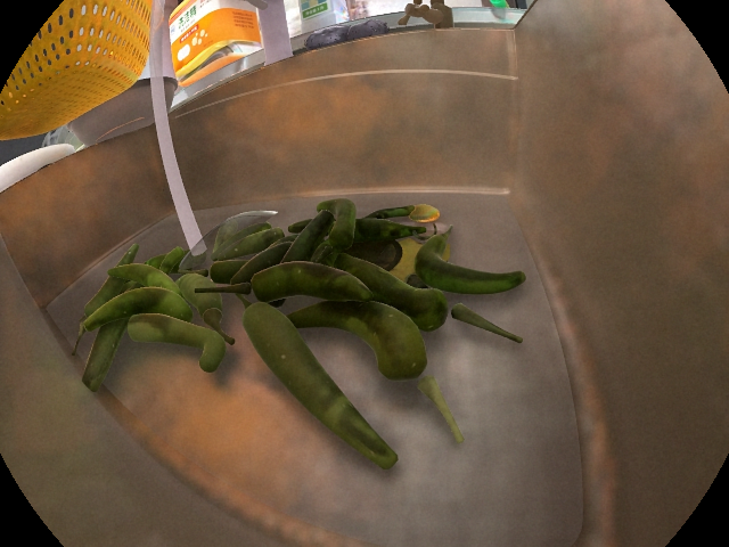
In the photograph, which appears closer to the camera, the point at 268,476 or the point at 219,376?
the point at 268,476

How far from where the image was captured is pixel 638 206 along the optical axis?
64mm

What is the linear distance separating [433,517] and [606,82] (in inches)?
7.19

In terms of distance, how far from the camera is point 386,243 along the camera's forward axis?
0.242 m

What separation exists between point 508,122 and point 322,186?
0.815 feet

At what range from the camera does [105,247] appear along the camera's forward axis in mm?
346

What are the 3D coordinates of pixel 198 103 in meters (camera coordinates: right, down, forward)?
(-0.273, -0.280, 0.344)

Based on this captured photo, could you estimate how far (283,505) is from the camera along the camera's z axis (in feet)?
0.226

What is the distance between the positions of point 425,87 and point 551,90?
0.521 ft

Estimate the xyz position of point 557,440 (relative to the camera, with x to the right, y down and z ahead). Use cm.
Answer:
(7.0, 6.1, 7.2)

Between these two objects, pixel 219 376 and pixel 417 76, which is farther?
pixel 417 76

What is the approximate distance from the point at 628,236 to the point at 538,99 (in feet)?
0.557

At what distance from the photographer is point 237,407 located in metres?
0.106

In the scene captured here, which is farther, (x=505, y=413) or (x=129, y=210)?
(x=129, y=210)

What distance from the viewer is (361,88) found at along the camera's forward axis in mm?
280

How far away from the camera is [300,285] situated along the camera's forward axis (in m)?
0.153

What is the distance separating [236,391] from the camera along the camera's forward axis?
0.372 ft

